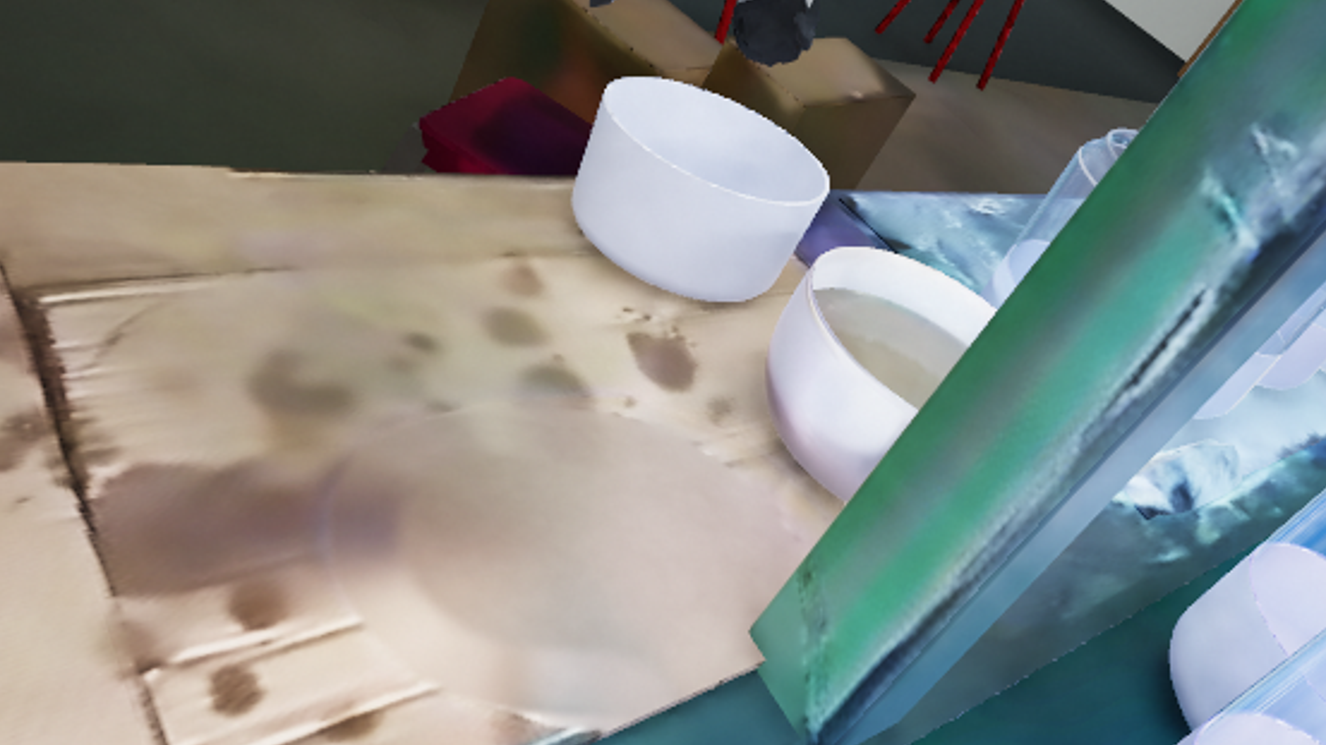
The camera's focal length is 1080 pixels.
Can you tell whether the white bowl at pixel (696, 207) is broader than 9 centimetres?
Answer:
yes
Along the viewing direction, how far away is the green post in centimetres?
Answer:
34.5 centimetres
